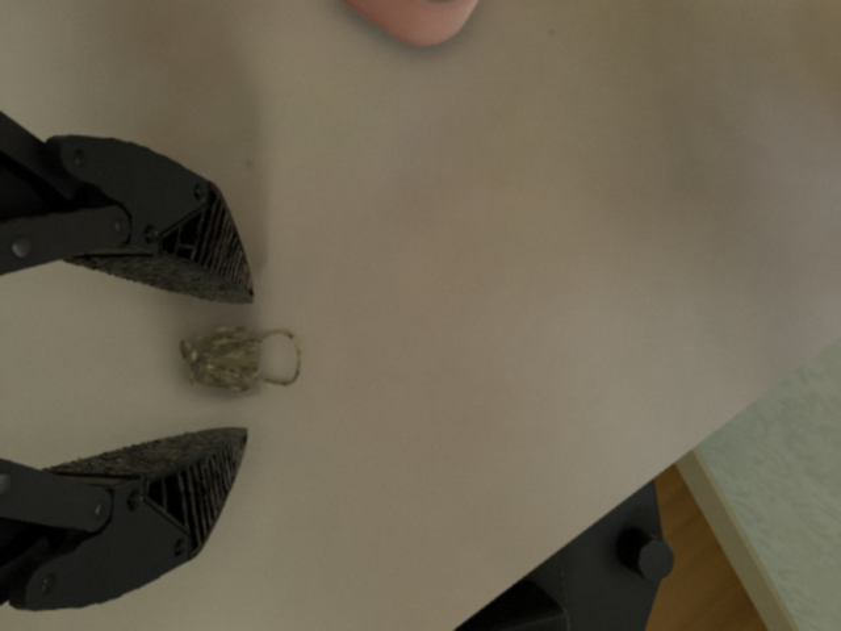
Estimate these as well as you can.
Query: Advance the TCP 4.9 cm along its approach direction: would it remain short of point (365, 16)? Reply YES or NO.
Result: NO
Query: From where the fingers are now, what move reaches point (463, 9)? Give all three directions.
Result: right: 8 cm, up: 14 cm, forward: 2 cm
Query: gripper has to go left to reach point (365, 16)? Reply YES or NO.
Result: NO
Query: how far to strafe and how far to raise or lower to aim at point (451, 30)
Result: right: 7 cm, up: 14 cm
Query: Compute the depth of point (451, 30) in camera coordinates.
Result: 23 cm
